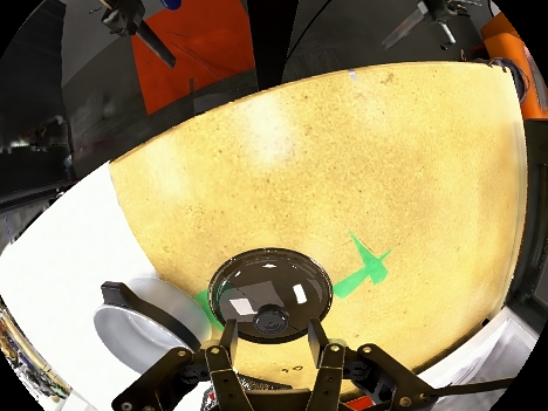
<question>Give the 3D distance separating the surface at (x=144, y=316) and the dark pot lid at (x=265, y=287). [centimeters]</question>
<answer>Approx. 10.5cm</answer>
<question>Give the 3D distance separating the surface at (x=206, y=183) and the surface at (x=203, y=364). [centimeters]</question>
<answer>Approx. 13.2cm</answer>
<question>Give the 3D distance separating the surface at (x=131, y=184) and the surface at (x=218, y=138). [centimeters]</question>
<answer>Approx. 9.4cm</answer>
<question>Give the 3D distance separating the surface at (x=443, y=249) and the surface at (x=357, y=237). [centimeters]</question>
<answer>Approx. 12.9cm</answer>
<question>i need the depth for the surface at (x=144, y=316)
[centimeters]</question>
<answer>Approx. 12.7cm</answer>
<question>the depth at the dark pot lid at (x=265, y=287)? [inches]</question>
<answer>Approx. 6.6in</answer>
